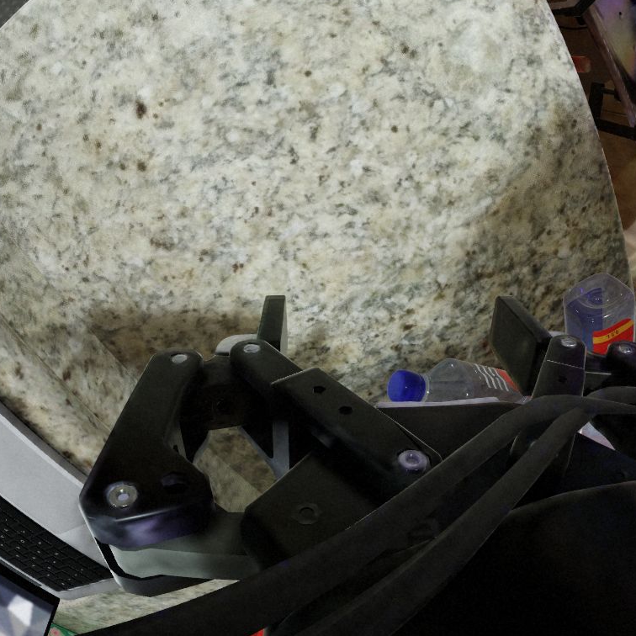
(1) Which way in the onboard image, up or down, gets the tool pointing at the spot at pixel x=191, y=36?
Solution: Should be up.
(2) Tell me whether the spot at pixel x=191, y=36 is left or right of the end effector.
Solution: Left, I think.
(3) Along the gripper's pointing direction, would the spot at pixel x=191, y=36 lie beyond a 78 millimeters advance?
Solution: yep
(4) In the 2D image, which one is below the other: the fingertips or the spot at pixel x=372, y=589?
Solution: The spot at pixel x=372, y=589 appears below the fingertips in the 2D image.
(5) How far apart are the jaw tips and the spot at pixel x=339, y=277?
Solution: Estimated at 186 millimeters.
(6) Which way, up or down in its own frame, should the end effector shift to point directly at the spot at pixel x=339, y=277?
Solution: Move down.
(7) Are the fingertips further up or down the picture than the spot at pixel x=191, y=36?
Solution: The fingertips are further down in the picture.
